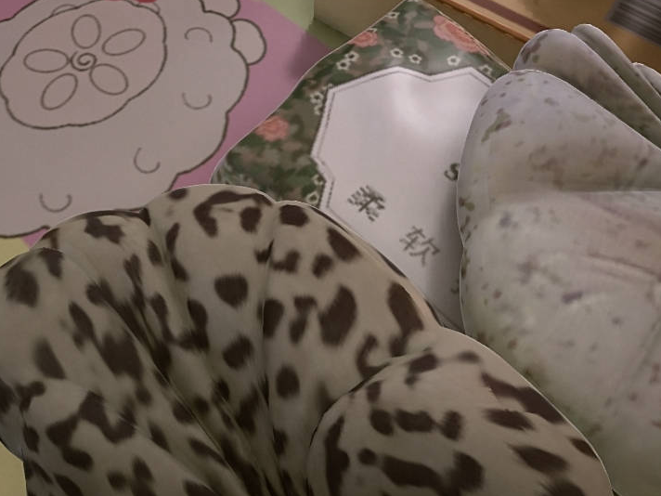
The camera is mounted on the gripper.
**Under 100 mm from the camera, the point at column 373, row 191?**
No.

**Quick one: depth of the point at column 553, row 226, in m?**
0.130 m.

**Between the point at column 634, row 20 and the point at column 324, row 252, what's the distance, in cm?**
22.5 cm.

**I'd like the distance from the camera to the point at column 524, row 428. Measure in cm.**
8.1 cm.

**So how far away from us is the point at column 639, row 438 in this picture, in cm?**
11.6 cm.

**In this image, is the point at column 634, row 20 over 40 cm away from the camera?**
No.

